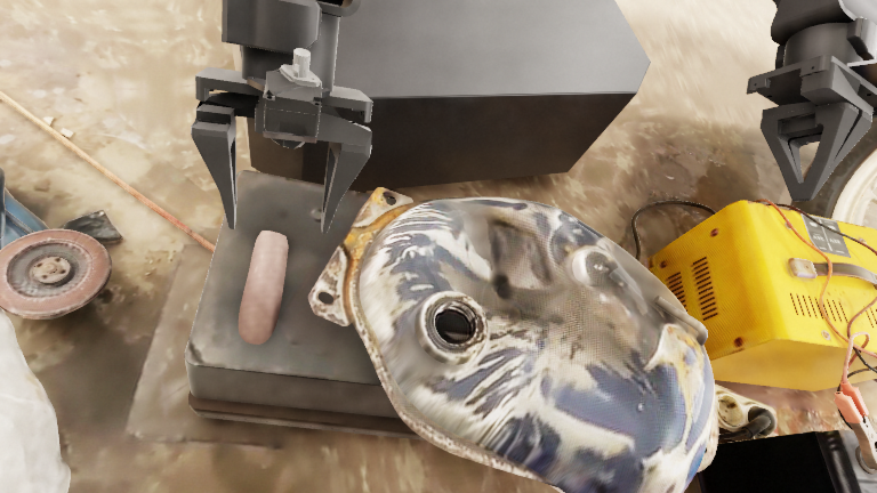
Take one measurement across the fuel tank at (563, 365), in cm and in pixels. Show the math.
Actual size ≈ 39.9 cm
Endpoints: (344, 235), (714, 456)
Apparent size = √((714 − 344)² + (456 − 235)²) = 431 px
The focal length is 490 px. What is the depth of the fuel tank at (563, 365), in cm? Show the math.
Distance = focal length × actual size / apparent size = 490 × 39.9 / 431 = 45.4 cm
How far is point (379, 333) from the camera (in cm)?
45.1
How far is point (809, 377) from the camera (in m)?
0.787
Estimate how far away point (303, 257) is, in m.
0.533
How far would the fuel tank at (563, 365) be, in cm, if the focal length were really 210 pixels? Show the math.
Distance = focal length × actual size / apparent size = 210 × 39.9 / 431 = 19.4 cm
